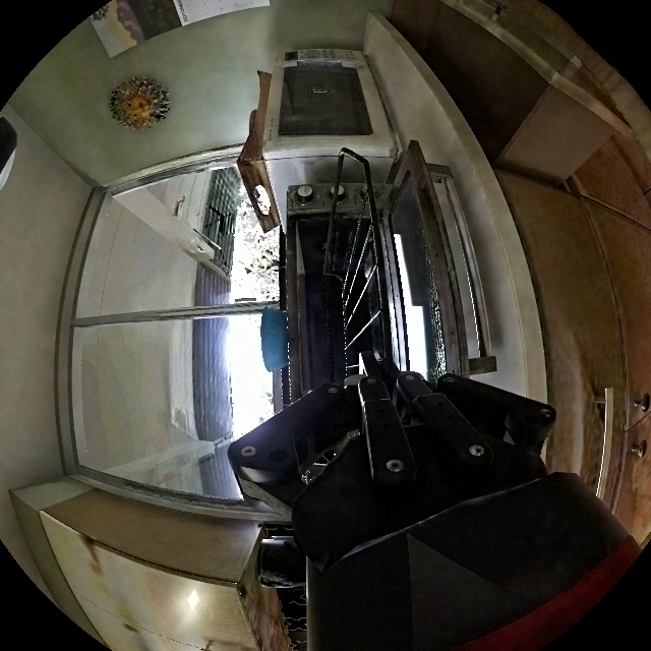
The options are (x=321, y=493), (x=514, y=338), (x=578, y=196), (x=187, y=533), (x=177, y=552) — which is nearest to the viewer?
(x=321, y=493)

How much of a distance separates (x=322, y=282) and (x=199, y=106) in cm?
95.7

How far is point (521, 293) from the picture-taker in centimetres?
23.0

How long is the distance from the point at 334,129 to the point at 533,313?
20.14 inches

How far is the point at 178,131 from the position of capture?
2.879 feet

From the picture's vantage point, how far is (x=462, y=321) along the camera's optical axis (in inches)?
9.56

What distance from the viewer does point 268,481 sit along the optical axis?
72 millimetres

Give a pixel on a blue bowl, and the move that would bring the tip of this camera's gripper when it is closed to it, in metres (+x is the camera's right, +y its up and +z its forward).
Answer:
[280, 359], offset (-0.103, -0.030, 0.262)

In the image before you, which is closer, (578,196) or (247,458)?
(247,458)

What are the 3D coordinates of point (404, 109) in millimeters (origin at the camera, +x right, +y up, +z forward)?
(168, 462, 425)

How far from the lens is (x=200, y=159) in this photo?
1.090 m

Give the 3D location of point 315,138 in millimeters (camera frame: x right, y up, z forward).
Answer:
(-20, 385, 461)

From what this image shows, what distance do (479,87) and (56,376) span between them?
6.347 feet

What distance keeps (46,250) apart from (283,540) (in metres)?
1.609

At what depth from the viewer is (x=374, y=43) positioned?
468 millimetres

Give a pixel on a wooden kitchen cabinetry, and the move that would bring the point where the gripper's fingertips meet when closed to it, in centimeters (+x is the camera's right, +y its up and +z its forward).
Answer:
(595,348), offset (32.4, -0.5, 5.7)

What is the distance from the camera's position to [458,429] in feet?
0.245

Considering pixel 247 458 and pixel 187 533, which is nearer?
pixel 247 458

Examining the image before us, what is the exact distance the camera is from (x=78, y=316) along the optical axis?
37.93 inches
